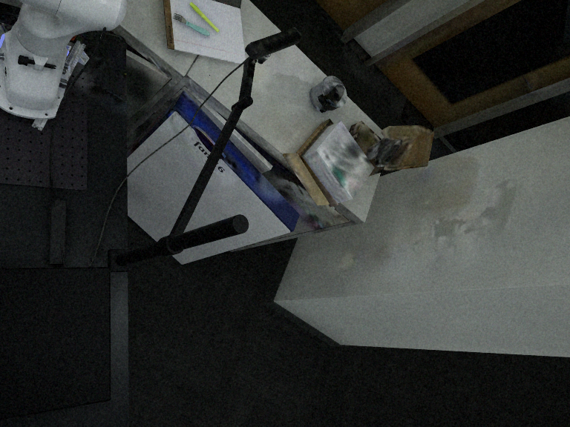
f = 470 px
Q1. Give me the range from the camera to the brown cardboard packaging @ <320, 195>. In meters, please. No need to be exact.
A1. 1.8

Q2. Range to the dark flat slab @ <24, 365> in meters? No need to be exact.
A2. 1.0

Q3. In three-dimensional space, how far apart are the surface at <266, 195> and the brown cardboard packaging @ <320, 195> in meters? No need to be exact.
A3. 0.2

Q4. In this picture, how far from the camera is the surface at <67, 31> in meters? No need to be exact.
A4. 1.0

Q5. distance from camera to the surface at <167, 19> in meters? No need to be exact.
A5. 1.5

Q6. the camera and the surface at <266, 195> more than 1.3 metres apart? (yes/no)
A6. yes

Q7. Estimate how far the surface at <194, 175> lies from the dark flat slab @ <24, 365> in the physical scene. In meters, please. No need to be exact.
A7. 0.9

